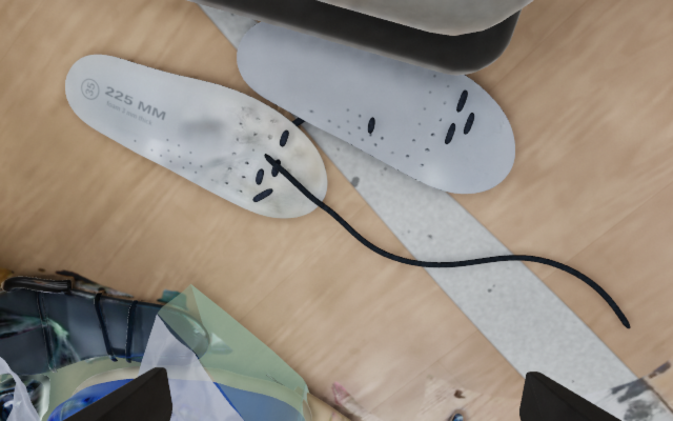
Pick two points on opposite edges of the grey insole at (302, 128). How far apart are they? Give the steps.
Physical span ≈ 34.7 cm
Edge pixels: (70, 68), (501, 181)
Span in pixels = sqrt((501 - 70)^2 + (181 - 68)^2) = 446 px
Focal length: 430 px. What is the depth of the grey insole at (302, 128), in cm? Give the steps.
Distance from the camera = focal length * physical span / span in pixels = 430 * 34.7 / 446 = 33.5 cm
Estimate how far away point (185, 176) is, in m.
0.346
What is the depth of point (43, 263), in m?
0.390
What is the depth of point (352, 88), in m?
0.318
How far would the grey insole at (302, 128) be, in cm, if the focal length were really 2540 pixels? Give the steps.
Distance from the camera = focal length * physical span / span in pixels = 2540 * 34.7 / 446 = 197.6 cm
